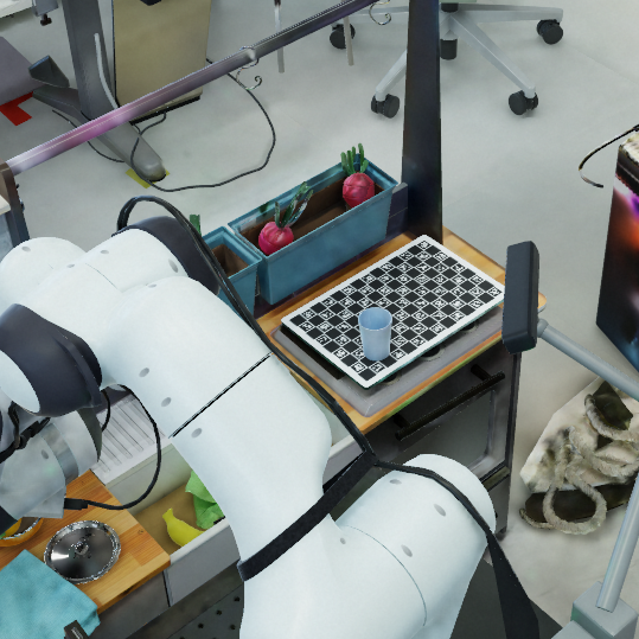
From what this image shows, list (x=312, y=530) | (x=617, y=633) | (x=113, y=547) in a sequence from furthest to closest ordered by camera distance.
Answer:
(x=113, y=547) > (x=617, y=633) > (x=312, y=530)

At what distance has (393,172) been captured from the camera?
325.0 centimetres

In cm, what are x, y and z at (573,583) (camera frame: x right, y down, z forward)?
(45.0, 46.6, 238.3)

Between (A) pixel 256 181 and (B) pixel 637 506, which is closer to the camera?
(B) pixel 637 506

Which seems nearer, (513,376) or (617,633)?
(617,633)

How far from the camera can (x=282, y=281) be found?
200.9 centimetres

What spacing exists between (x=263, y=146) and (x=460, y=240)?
4.103 ft

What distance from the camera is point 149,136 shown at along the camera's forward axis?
3.397 meters

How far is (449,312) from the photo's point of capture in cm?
200.7

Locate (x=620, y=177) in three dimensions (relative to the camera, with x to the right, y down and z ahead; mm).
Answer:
(582, -274, 2535)

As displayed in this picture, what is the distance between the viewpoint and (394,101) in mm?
3381

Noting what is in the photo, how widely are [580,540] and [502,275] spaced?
1.963 ft

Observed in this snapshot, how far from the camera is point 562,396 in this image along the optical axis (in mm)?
2699

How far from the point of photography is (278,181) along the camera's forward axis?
3241mm

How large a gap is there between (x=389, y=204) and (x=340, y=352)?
0.877 feet

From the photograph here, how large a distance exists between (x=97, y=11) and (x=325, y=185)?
1360 millimetres

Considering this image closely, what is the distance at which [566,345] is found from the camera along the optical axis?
61.75 inches

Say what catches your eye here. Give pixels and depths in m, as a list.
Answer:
- blue cloth [20, 628]: 1.684 m
